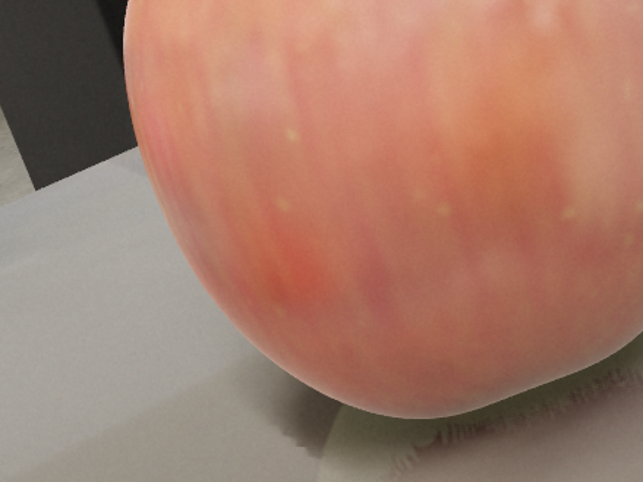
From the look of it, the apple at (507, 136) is 0.19 m from the camera.
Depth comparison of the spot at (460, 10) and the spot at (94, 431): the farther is the spot at (94, 431).
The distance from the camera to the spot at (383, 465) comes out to 0.22 m.
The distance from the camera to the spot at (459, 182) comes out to 0.19 m.
